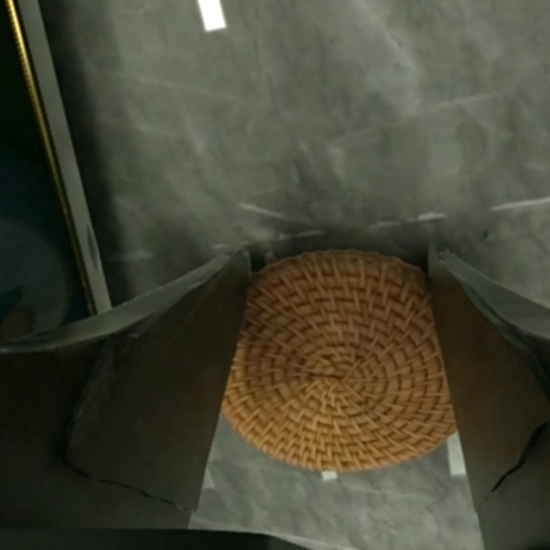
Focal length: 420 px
Pixel (426, 67) or pixel (443, 471): which one is farther away from the camera?
pixel (443, 471)
What's the camera depth reading for pixel (459, 42)? Roughly is fine.
approximately 10 cm
Roughly how far is pixel (426, 67) from pixel (133, 384) in the actual scene? Roughly is fine.
approximately 11 cm
Would pixel (404, 52) be farther from the viewpoint than pixel (81, 97)? True or false?
false
Measure the straight-line distance from pixel (459, 42) to pixel (81, 97). Roughly is fine.
approximately 12 cm
Give the 3D distance separating pixel (404, 52) and pixel (448, 369). Roughly is fine.
approximately 9 cm
